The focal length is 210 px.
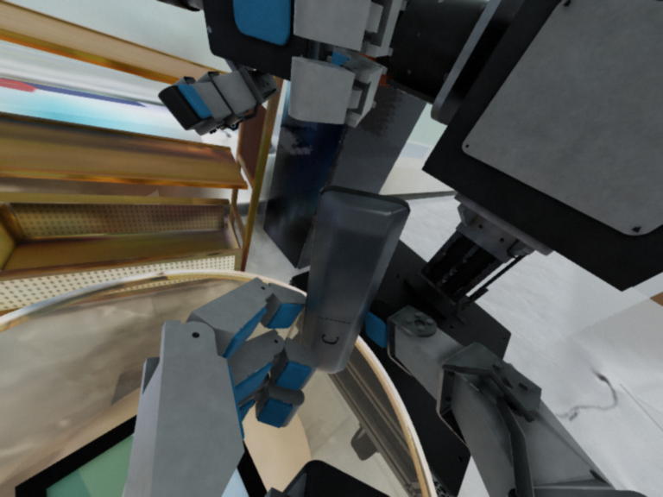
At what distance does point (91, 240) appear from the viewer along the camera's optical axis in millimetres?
742

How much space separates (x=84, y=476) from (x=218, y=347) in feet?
0.828

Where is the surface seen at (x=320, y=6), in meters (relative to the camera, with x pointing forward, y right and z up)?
(0.087, -0.004, 0.099)

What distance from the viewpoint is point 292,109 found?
114 millimetres

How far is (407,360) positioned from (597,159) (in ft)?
1.087

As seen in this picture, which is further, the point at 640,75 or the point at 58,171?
the point at 58,171

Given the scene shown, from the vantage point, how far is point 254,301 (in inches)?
4.98

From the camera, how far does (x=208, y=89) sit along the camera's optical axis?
182mm

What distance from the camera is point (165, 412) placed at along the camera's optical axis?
2.46 inches

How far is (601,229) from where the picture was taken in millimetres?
257

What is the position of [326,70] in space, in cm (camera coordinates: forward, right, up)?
(10.4, -0.2, 8.7)

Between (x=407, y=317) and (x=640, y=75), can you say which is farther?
(x=640, y=75)

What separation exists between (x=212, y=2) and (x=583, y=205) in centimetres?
45.4

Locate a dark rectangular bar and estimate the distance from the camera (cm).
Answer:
(362, 235), 9.5 cm

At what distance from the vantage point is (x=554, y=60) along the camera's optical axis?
0.251 meters

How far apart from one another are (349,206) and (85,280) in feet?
2.837

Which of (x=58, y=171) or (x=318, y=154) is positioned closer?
(x=58, y=171)

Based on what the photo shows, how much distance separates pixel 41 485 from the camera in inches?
7.16
